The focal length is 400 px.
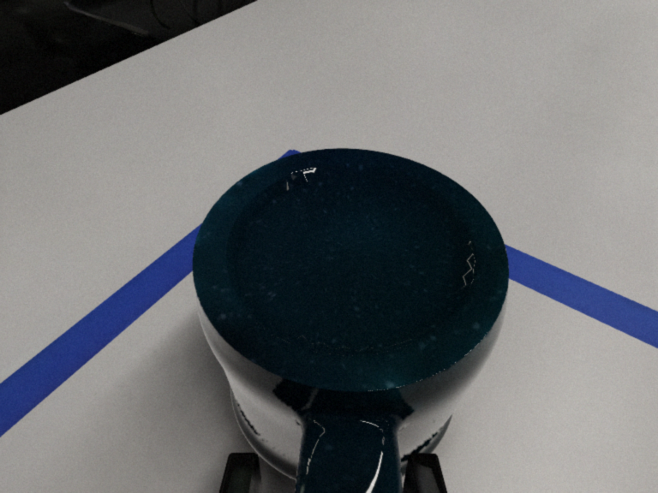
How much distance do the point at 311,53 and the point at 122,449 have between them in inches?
15.07

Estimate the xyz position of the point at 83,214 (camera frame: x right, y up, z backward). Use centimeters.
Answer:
(-16.1, 2.1, -26.1)

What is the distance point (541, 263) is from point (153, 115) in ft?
1.039

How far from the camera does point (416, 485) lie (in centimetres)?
9.7

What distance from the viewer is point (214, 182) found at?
0.920ft

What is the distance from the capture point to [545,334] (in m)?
0.203

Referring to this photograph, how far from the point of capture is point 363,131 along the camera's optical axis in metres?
0.321

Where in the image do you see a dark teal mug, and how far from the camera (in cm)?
(320, 290), 11.4 cm

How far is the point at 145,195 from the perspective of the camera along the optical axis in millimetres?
272

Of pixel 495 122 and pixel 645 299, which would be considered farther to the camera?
pixel 495 122

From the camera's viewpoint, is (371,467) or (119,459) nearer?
(371,467)

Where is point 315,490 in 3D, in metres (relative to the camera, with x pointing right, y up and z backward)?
(-0.003, -0.052, -0.085)

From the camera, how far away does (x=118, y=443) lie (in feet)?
0.558

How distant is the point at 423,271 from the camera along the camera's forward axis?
11.7 cm

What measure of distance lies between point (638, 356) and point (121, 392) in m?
0.248

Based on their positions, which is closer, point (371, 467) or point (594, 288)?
point (371, 467)

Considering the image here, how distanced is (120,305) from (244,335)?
5.81 inches

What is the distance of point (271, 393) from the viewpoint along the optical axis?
0.323ft
